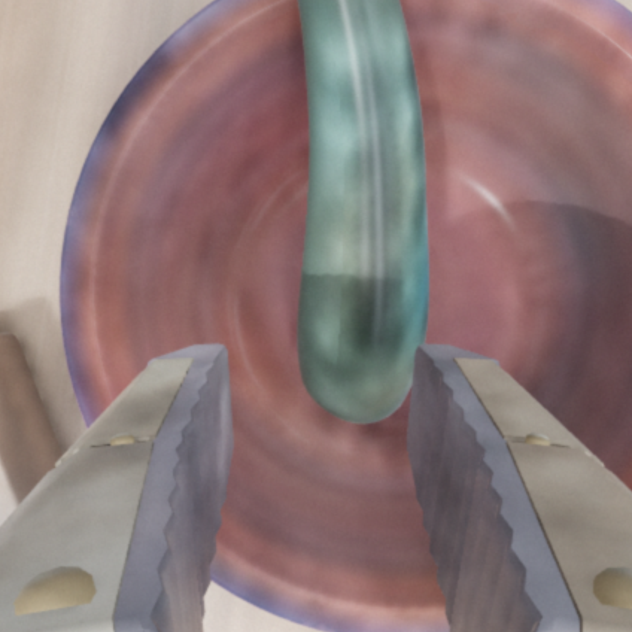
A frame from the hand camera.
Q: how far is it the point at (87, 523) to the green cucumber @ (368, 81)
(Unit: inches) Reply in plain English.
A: Around 4.3 inches.
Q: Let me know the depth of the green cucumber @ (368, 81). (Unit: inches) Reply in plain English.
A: I'd estimate 5.5 inches.
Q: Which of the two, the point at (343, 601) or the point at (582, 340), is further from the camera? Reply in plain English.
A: Looks like the point at (582, 340).
